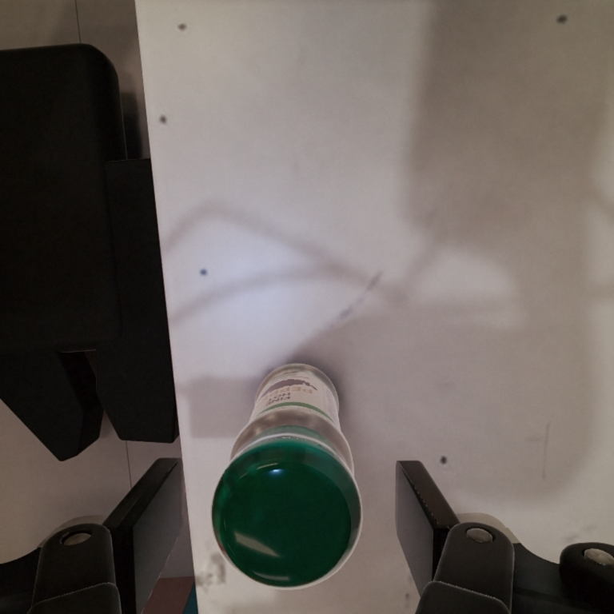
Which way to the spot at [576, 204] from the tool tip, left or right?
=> Going by the photo, right.
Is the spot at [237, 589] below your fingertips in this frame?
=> Yes.
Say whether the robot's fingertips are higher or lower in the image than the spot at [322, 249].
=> The robot's fingertips are lower in the image.
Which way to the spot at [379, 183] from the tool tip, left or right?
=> Going by the photo, right.
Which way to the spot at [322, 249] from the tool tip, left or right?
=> Going by the photo, right.
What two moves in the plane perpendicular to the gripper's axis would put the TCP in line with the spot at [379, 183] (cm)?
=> The gripper should go 3.9 centimetres to the right and 10.5 centimetres up.
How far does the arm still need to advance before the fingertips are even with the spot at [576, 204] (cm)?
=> 7.4 centimetres or so.
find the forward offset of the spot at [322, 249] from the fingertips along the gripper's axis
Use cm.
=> About 7.5 centimetres.
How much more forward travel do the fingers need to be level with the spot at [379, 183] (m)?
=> 0.075 metres more.
